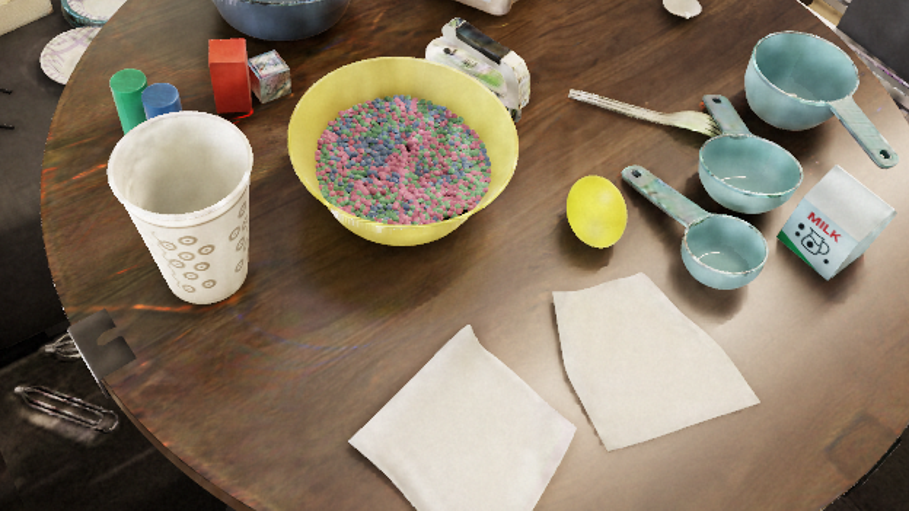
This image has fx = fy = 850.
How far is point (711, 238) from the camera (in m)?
0.677
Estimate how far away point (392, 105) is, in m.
0.707
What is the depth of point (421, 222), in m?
0.634
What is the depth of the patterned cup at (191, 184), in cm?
62.0
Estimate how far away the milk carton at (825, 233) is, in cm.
69.2
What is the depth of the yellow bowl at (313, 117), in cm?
69.2
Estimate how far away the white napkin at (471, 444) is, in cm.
54.4
